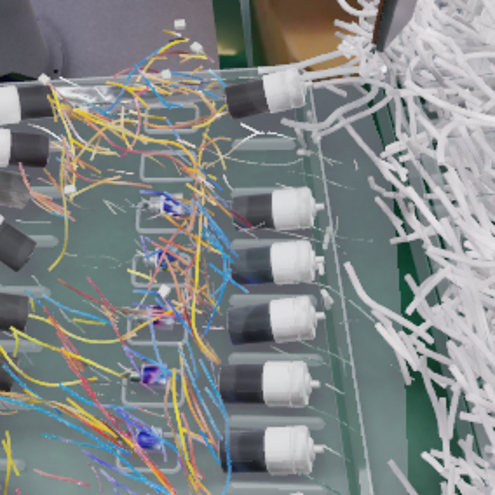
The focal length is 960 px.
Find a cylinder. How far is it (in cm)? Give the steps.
Position in the image: (255, 211)
Edges: (238, 215), (323, 205)
Size in pixels = √((323 - 238)² + (215 - 205)²) = 86 px
Actual size ≈ 5.6 cm
Depth = focal length × actual size / size in pixels = 960 × 5.6 / 86 = 62.5 cm
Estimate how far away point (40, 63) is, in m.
1.168
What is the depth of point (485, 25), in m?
0.553
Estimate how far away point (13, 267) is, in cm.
63.3
